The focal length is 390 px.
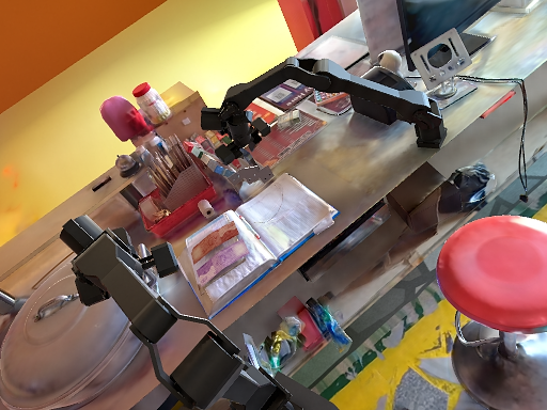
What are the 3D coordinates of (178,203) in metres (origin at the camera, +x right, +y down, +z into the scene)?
(-0.327, -0.006, 1.334)

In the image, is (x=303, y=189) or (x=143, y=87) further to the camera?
(x=143, y=87)

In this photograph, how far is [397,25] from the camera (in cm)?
138.7

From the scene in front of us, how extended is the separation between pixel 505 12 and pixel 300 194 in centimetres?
99.9

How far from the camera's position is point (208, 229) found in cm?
115.8

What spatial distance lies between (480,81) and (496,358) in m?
0.968

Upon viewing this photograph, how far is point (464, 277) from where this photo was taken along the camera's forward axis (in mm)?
1062

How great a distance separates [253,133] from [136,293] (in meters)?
0.803

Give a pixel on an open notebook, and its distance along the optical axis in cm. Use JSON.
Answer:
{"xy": [297, 218], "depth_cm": 108.1}

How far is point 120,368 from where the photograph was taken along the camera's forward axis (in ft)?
3.230

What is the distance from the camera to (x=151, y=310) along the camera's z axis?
45.0 centimetres

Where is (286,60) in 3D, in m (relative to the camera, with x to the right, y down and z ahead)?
(0.033, -0.360, 0.961)

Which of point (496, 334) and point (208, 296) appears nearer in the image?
point (208, 296)

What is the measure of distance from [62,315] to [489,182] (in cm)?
141.0

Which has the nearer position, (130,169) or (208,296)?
(208,296)

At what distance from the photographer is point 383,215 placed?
3.672ft

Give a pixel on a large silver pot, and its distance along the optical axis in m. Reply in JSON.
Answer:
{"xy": [88, 387], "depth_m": 0.926}

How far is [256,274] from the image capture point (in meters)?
1.002

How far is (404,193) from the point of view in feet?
4.566
